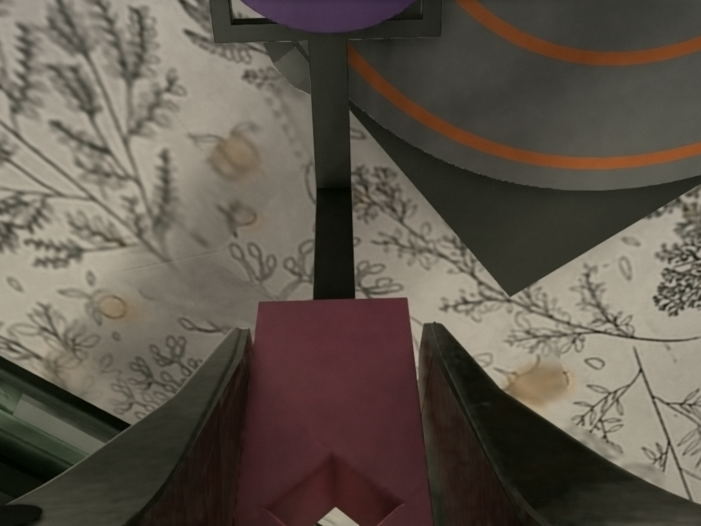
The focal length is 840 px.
**What's the depth to pixel (556, 464)?
[A] 2 inches
[B] 3 inches
[C] 6 inches
[D] 12 inches**
B

**camera to pixel (616, 504) distance pls
[A] 6 inches
[B] 3 inches**
B

**Please report the distance between the lens and pixel (466, 477).
[A] 9 inches
[B] 4 inches**
B

